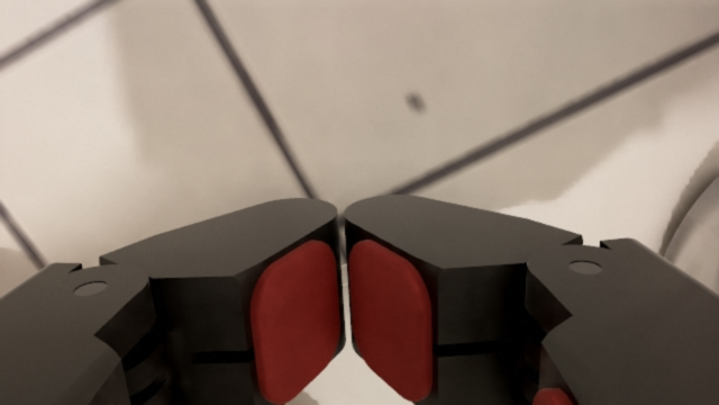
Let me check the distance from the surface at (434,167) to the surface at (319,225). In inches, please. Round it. They're about 3 inches apart.
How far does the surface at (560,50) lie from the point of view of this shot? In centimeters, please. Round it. Estimated at 19 centimeters.
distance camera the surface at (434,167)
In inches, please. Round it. 8 inches from the camera.
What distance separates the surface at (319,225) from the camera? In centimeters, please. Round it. Roughly 14 centimeters.
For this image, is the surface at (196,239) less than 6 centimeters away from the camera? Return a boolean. false
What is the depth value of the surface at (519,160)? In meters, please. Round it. That's 0.20 meters.
